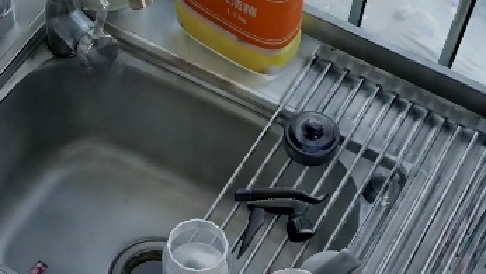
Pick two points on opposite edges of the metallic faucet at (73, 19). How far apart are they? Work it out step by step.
Physical span ≈ 5.0 cm
Edges: (45, 22), (89, 18)
Span in the image = √((89 - 45)² + (22 - 18)²) = 44 px
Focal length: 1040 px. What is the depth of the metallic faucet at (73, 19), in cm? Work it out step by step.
Distance = focal length · physical span / span in the image = 1040 · 5.0 / 44 = 118.2 cm
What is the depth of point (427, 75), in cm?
116.5
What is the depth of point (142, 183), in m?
1.31
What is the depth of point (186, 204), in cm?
129.9
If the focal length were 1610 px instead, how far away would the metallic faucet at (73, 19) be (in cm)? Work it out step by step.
Distance = focal length · physical span / span in the image = 1610 · 5.0 / 44 = 183.0 cm
